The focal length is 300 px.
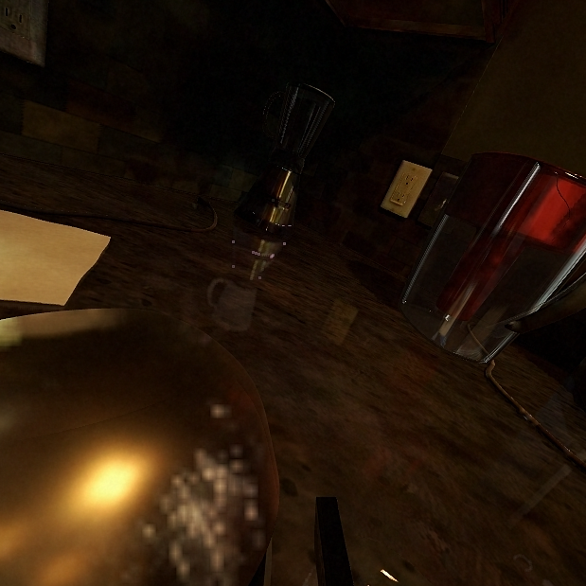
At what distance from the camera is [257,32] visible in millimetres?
626

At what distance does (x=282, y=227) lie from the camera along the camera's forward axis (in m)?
0.667

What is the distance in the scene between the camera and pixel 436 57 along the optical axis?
67.1cm

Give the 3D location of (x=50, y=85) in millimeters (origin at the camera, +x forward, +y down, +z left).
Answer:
(444, -305, 357)

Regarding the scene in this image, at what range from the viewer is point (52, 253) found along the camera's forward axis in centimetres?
26.1

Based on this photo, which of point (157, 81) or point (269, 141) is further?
point (269, 141)

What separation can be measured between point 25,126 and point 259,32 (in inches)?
18.85

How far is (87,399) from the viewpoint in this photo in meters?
0.061

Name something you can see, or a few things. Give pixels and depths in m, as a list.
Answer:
- beige sheet [36, 248]: 0.258 m
- blender jug [296, 117]: 0.599 m
- power cord [577, 459]: 0.279 m
- clear container [461, 301]: 0.378 m

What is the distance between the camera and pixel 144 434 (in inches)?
2.43

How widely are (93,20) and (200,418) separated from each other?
62.9cm

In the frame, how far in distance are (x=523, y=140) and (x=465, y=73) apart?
0.193 metres

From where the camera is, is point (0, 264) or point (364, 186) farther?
point (364, 186)

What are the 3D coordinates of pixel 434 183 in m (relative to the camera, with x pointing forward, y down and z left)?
(0.697, -0.252, -0.324)

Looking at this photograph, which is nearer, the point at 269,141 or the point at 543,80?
the point at 543,80

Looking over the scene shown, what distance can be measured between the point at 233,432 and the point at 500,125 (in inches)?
31.34

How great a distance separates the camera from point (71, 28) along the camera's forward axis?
430mm

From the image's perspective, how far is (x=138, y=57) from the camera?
19.81 inches
